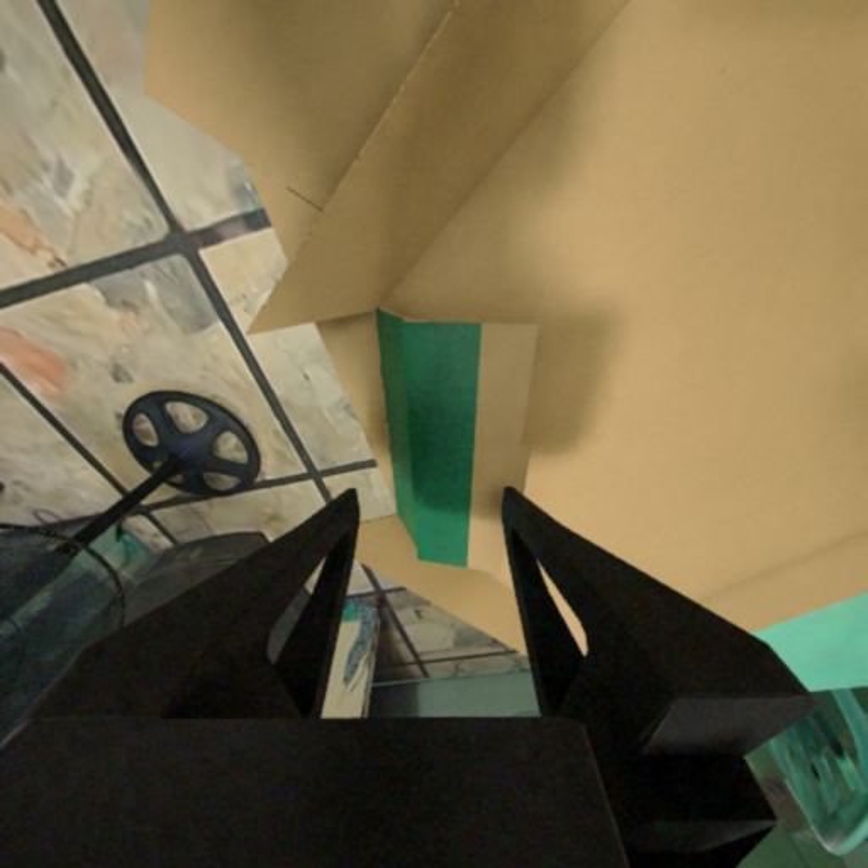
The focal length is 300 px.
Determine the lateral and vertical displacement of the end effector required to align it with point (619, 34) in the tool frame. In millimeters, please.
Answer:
right by 57 millimeters / up by 139 millimeters
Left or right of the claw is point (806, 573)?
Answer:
right
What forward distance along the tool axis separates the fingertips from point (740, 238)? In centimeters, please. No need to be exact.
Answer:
5 centimeters
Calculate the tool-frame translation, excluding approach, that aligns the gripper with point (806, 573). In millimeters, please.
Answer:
right by 259 millimeters / down by 108 millimeters
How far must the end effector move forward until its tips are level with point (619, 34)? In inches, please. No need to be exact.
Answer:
2 inches
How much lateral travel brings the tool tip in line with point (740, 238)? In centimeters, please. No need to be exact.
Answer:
right by 12 centimeters
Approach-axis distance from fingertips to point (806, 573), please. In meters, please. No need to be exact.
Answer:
0.04 meters
